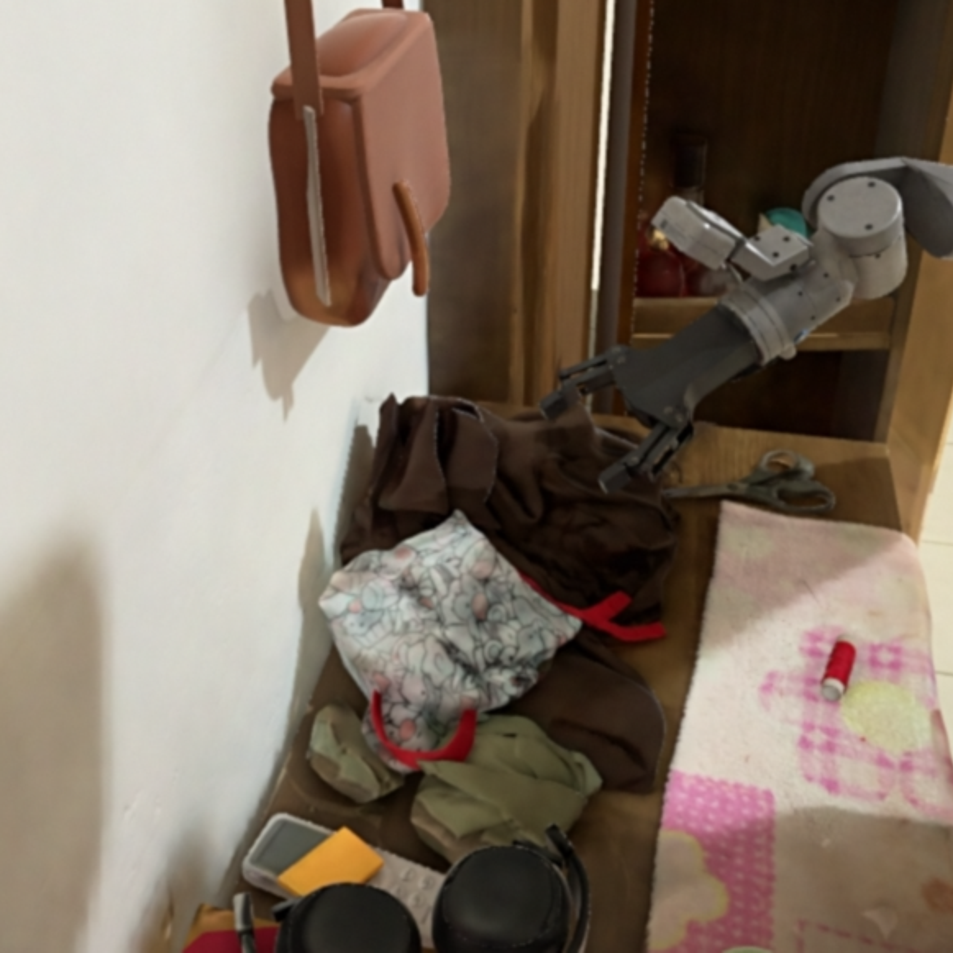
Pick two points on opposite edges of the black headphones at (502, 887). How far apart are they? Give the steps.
True size ≈ 7.9 cm
Edges: (440, 887), (590, 887)
Apparent size = 590 - 440 = 150 px
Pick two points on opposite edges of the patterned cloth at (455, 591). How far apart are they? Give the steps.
True size ≈ 13.4 cm
Edges: (420, 535), (521, 695)
Apparent size = √((521 - 420)² + (695 - 535)²) = 189 px
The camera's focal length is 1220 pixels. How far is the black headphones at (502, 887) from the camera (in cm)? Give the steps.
Distance from the camera = focal length × true size / apparent size = 1220 × 7.9 / 150 = 64.3 cm
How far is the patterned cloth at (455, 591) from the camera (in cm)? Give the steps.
Distance from the camera = focal length × true size / apparent size = 1220 × 13.4 / 189 = 86.5 cm
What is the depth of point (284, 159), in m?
0.688
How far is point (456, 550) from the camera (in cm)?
87.4
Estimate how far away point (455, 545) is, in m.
0.878
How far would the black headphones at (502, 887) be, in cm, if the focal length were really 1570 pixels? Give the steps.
Distance from the camera = focal length × true size / apparent size = 1570 × 7.9 / 150 = 82.7 cm
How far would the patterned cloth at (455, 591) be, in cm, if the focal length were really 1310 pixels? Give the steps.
Distance from the camera = focal length × true size / apparent size = 1310 × 13.4 / 189 = 92.9 cm
